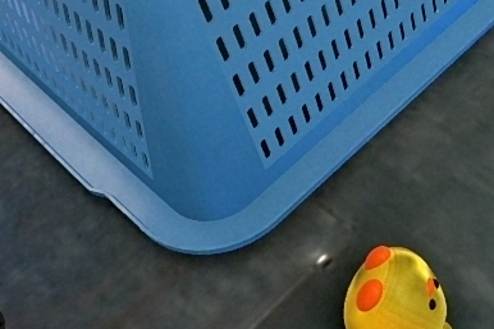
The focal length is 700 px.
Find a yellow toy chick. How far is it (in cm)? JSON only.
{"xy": [392, 282], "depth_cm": 22.0}
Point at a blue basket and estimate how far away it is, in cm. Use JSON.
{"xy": [218, 154], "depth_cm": 25.8}
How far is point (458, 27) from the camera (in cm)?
33.1
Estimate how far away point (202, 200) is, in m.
0.269
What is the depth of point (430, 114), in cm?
30.4
